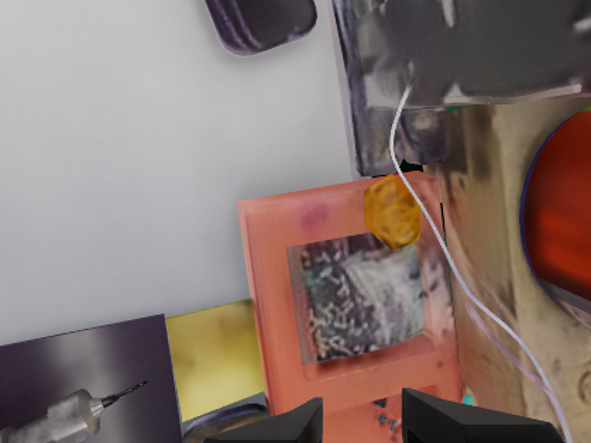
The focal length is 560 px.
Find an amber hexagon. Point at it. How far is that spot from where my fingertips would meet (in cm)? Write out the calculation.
Where the fingertips would meet: at (362, 412), depth: about 17.9 cm
Amber hexagon: at (381, 215), depth: about 23.5 cm
Ahead = object depth - fingertip depth = 23.5 - 17.9 = 5.6 cm
Right of the fingertips: about 1.1 cm
Down from the fingertips: about -5.7 cm
Total distance = sqrt(ahead^2 + right^2 + down^2) = sqrt(5.6^2 + 1.1^2 + (-5.7)^2) = 8.1 cm
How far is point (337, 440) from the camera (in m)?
0.258
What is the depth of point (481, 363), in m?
0.247
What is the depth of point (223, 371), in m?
0.248
